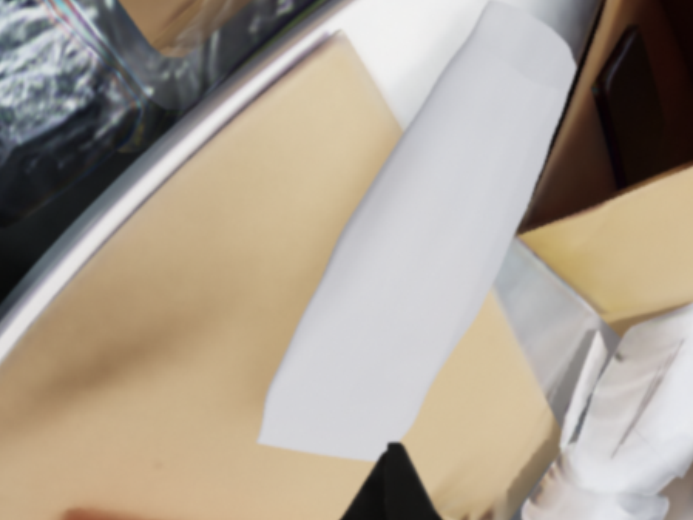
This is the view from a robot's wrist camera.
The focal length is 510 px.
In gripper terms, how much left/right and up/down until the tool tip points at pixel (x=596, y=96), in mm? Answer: 126 mm to the right, 76 mm up.
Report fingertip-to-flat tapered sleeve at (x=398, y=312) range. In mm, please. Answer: 80 mm.
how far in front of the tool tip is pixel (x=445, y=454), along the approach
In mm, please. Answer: 156 mm.
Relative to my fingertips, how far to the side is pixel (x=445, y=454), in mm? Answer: 29 mm to the right.
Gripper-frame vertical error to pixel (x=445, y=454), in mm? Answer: 138 mm down.
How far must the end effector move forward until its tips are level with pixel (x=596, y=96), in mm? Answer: 240 mm.
